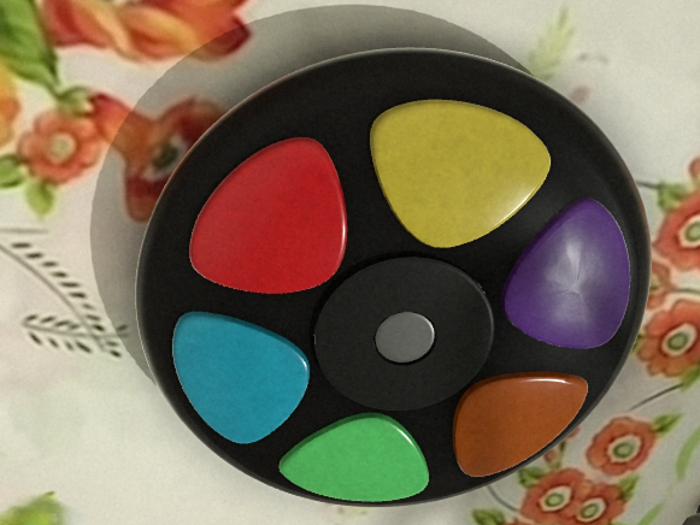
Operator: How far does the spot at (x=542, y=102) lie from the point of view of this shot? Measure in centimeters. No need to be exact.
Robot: Its depth is about 21 centimeters.
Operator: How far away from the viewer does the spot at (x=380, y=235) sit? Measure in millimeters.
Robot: The depth is 218 millimeters.
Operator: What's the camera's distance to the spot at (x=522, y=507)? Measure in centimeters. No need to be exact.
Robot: 32 centimeters from the camera.
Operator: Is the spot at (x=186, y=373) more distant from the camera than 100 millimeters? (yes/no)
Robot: yes
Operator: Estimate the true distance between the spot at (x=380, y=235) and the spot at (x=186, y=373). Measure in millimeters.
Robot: Roughly 73 millimeters in a straight line.
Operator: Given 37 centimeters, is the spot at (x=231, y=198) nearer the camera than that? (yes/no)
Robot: yes
